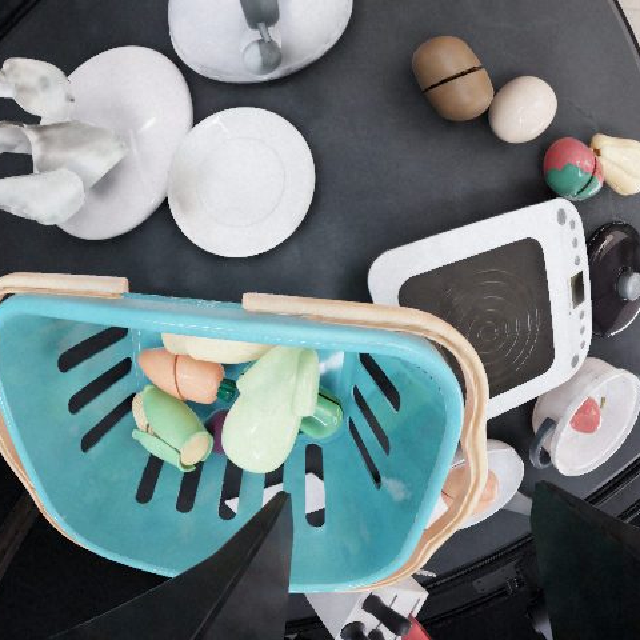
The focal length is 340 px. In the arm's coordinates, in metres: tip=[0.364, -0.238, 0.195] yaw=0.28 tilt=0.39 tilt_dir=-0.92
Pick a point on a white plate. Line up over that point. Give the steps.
White plate: at (255, 204)
Spot straight below the gripper: (352, 323)
Error right in the picture ≈ -0.059 m
Error up in the picture ≈ 0.069 m
Picture right, in the arm's axes = (cos(yaw), sin(yaw)) = (cos(0.28), sin(0.28)) = (0.961, 0.276)
Picture up, in the arm's axes = (-sin(yaw), cos(yaw)) = (-0.276, 0.961)
Move = error right × picture right + error up × picture up = -0.059 × (0.961, 0.276) + 0.069 × (-0.276, 0.961) = (-0.076, 0.050) m
New position = tip + move = (0.364, -0.238) + (-0.076, 0.050) = (0.288, -0.188) m
Distance to move = √((-0.076)² + 0.050²) = 0.091 m
Lined up already (within 0.02 m)? 0.091 ≥ 0.02, so no
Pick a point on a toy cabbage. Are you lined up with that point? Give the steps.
Toy cabbage: at (271, 420)
Spot straight below the gripper: (352, 323)
Error right in the picture ≈ -0.049 m
Error up in the picture ≈ -0.046 m
Picture right, in the arm's axes = (cos(yaw), sin(yaw)) = (cos(0.28), sin(0.28)) = (0.961, 0.276)
Picture up, in the arm's axes = (-sin(yaw), cos(yaw)) = (-0.276, 0.961)
Move = error right × picture right + error up × picture up = -0.049 × (0.961, 0.276) + (-0.046) × (-0.276, 0.961) = (-0.034, -0.058) m
New position = tip + move = (0.364, -0.238) + (-0.034, -0.058) = (0.330, -0.296) m
Distance to move = √((-0.034)² + (-0.058)²) = 0.067 m
Lined up (within 0.02 m)? 0.067 ≥ 0.02, so no
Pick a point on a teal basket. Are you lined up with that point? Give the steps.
Teal basket: at (68, 307)
Spot straight below the gripper: (352, 323)
Error right in the picture ≈ -0.115 m
Error up in the picture ≈ 0.038 m
Picture right, in the arm's axes = (cos(yaw), sin(yaw)) = (cos(0.28), sin(0.28)) = (0.961, 0.276)
Picture up, in the arm's axes = (-sin(yaw), cos(yaw)) = (-0.276, 0.961)
Move = error right × picture right + error up × picture up = -0.115 × (0.961, 0.276) + 0.038 × (-0.276, 0.961) = (-0.121, 0.005) m
New position = tip + move = (0.364, -0.238) + (-0.121, 0.005) = (0.243, -0.233) m
Distance to move = √((-0.121)² + 0.005²) = 0.121 m
Lined up (within 0.02 m)? 0.121 ≥ 0.02, so no
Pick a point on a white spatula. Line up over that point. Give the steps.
White spatula: at (59, 143)
Spot straight below the gripper: (352, 323)
Error right in the picture ≈ -0.164 m
Error up in the picture ≈ 0.118 m
Picture right, in the arm's axes = (cos(yaw), sin(yaw)) = (cos(0.28), sin(0.28)) = (0.961, 0.276)
Picture up, in the arm's axes = (-sin(yaw), cos(yaw)) = (-0.276, 0.961)
Move = error right × picture right + error up × picture up = -0.164 × (0.961, 0.276) + 0.118 × (-0.276, 0.961) = (-0.190, 0.068) m
New position = tip + move = (0.364, -0.238) + (-0.190, 0.068) = (0.174, -0.170) m
Distance to move = √((-0.190)² + 0.068²) = 0.202 m
Lined up already (within 0.02 m)? 0.202 ≥ 0.02, so no
